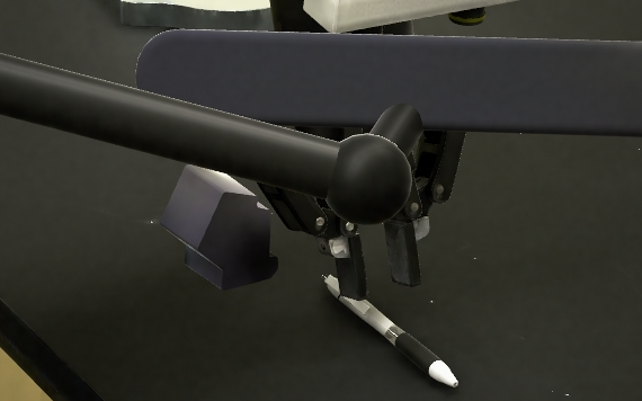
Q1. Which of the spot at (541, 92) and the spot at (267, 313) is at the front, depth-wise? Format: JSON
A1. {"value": "spot at (541, 92)"}

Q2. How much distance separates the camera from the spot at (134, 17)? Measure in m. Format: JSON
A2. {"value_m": 1.64}

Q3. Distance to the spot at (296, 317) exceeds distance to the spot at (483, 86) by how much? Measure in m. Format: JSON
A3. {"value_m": 0.57}

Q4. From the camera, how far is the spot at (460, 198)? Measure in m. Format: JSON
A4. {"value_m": 1.40}

